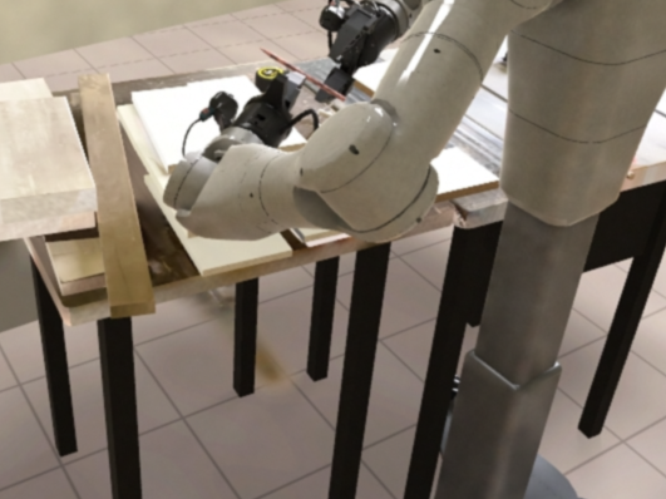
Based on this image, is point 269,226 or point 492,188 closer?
point 269,226

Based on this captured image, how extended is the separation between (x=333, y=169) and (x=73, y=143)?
1.931ft

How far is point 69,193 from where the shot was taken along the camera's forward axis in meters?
1.12

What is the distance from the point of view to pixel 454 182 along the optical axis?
1.41 metres

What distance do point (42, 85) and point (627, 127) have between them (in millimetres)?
997

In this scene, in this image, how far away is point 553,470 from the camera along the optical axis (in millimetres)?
1986

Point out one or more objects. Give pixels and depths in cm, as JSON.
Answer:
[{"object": "long brown plank", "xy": [128, 241], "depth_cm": 113.5}, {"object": "large cream board", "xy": [148, 151], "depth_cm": 138.9}]

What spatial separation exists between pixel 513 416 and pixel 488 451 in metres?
0.10

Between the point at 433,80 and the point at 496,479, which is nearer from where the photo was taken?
the point at 433,80

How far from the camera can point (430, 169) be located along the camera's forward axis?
2.716 ft

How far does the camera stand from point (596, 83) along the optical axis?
3.362 ft

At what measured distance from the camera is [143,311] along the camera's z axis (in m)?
1.04

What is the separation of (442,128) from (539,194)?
0.38m

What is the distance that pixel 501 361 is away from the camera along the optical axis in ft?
4.47

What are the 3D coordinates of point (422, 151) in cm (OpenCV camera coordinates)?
(8.3, -9.2, 80.5)

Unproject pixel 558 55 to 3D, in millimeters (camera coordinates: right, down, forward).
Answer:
(269, -232, 1033)

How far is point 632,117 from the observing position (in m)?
1.11

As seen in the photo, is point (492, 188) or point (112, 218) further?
point (492, 188)
